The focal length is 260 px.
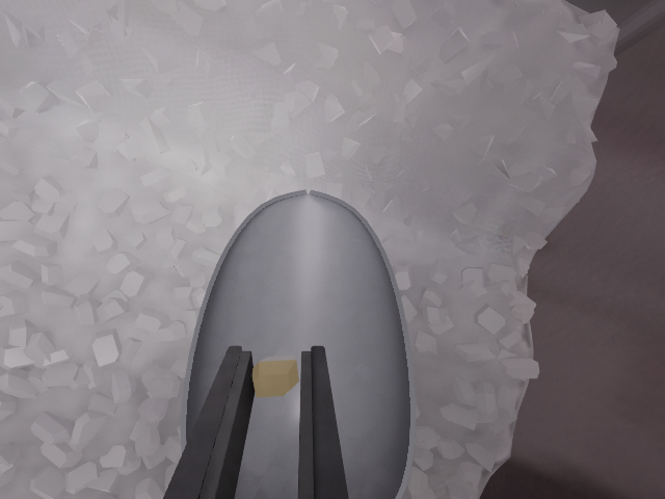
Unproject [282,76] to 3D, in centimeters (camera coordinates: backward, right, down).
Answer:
(-11.5, -2.4, -7.7)

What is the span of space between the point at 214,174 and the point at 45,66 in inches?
3.14

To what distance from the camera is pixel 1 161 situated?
0.093m

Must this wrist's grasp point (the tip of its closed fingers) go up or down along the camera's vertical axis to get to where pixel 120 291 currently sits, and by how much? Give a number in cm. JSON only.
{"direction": "up", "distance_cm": 2.0}

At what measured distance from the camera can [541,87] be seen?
13.0 cm

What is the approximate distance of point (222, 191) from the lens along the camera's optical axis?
0.396 feet

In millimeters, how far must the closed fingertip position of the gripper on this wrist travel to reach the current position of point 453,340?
88

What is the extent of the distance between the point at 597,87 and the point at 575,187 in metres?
0.051

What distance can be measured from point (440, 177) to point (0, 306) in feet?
0.701

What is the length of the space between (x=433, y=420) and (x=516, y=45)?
179 millimetres

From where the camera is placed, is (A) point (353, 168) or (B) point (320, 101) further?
(A) point (353, 168)

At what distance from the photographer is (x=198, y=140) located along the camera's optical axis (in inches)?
4.46

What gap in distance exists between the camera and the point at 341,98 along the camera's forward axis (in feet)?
0.449

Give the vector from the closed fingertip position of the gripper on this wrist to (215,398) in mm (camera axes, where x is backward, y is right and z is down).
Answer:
(21, -12, -1)

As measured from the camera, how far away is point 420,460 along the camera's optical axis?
130mm

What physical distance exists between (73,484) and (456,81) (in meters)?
0.262

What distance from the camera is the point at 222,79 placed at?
0.110m

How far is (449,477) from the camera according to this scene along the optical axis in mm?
136

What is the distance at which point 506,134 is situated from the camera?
13.1 centimetres

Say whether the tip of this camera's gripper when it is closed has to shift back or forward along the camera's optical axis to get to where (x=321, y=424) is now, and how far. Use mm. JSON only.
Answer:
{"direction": "back", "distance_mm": 24}

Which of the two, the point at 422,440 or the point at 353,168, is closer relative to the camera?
the point at 422,440

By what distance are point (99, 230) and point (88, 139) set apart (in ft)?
0.129

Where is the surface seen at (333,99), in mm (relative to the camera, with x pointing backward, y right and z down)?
(-131, -1, -75)

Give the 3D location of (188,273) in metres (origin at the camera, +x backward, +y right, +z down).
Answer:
(-0.122, -0.072, 0.012)
